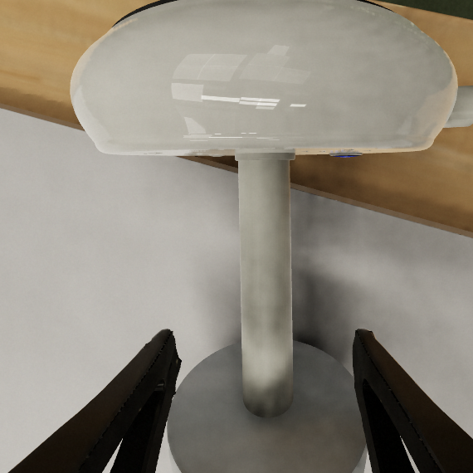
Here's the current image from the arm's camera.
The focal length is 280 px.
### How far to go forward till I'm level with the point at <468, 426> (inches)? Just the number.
0.8

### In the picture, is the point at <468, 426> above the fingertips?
No

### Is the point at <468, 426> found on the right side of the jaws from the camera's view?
Yes

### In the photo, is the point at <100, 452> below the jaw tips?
Yes

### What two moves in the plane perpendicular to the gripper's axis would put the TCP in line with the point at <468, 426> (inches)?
right 4.8, down 4.2

